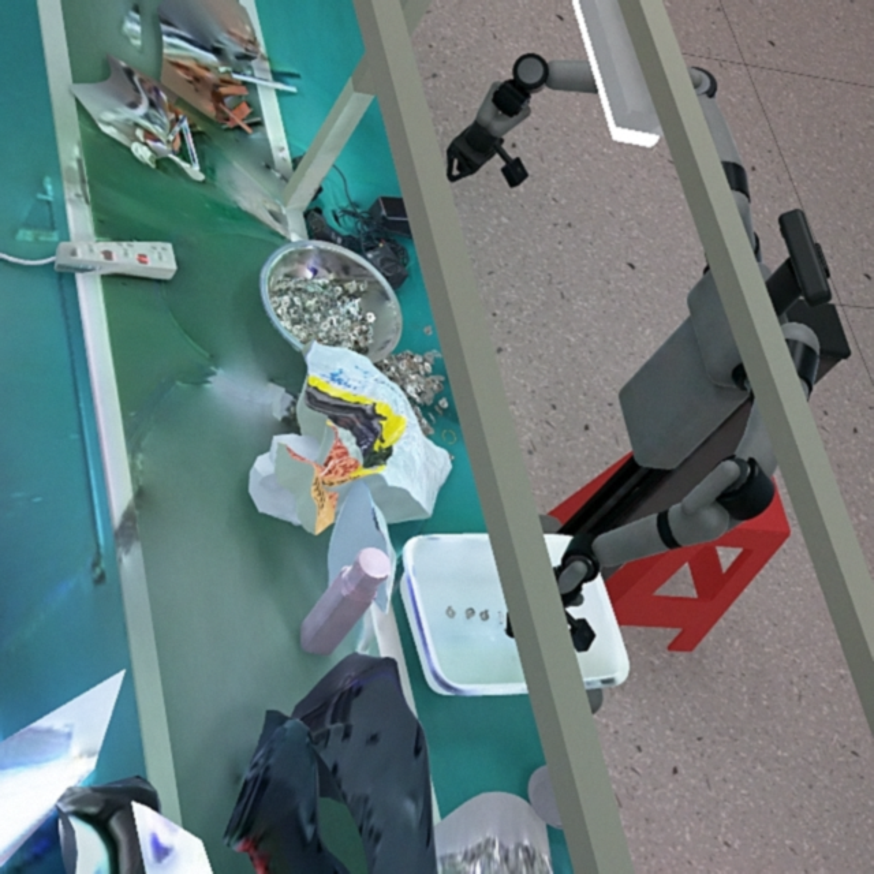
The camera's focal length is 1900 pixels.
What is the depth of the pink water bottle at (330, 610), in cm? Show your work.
Actual span ≈ 7.0 cm
Endpoints: (318, 601), (353, 626)
Span in pixels = √((353 - 318)² + (626 - 601)²) = 43 px
Depth = focal length · actual span / span in pixels = 1900 · 7.0 / 43 = 309.3 cm
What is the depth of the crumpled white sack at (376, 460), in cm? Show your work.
Actual span ≈ 26.7 cm
Endpoints: (300, 428), (439, 487)
Span in pixels = √((439 - 300)² + (487 - 428)²) = 151 px
Depth = focal length · actual span / span in pixels = 1900 · 26.7 / 151 = 336.0 cm
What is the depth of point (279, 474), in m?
3.073
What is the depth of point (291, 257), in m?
3.413
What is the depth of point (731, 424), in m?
3.407
